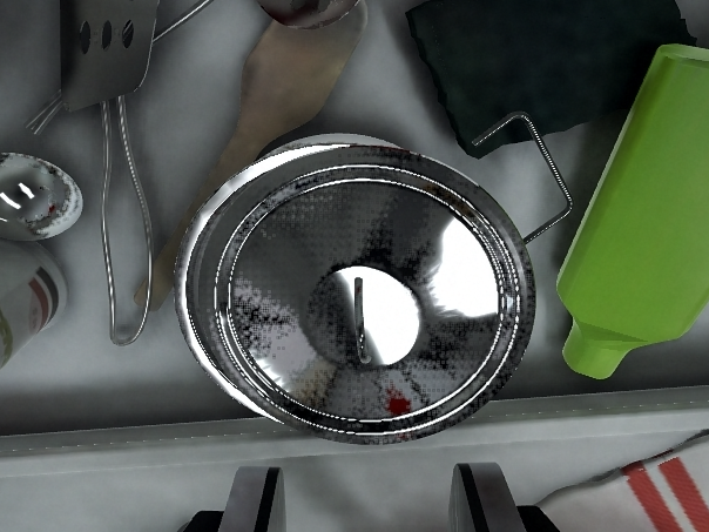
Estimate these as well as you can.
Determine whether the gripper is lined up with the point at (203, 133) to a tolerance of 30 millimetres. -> no
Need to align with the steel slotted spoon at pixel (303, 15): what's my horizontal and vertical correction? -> 16 millimetres to the left, then 79 millimetres up
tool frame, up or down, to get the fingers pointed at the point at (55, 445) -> down
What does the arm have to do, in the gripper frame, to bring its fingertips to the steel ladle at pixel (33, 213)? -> 105 millimetres to the left, then 21 millimetres up, then 90 millimetres forward
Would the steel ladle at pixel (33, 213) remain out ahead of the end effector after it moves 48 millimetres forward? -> yes
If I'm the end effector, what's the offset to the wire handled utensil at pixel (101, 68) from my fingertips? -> 77 millimetres to the left, then 64 millimetres up, then 96 millimetres forward
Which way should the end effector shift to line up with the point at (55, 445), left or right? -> left
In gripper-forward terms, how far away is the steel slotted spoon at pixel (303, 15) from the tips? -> 94 millimetres
